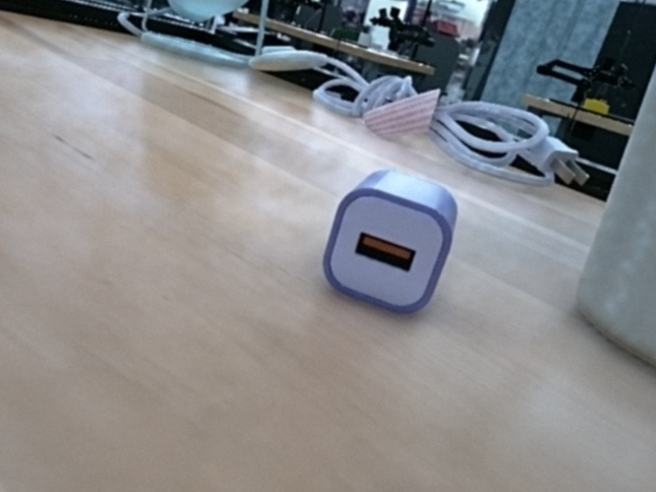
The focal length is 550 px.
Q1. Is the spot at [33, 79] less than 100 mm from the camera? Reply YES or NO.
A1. NO.

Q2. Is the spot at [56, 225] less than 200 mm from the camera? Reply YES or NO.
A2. YES.

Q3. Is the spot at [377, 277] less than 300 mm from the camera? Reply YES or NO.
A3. YES.

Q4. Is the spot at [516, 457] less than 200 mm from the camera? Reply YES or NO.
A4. YES.

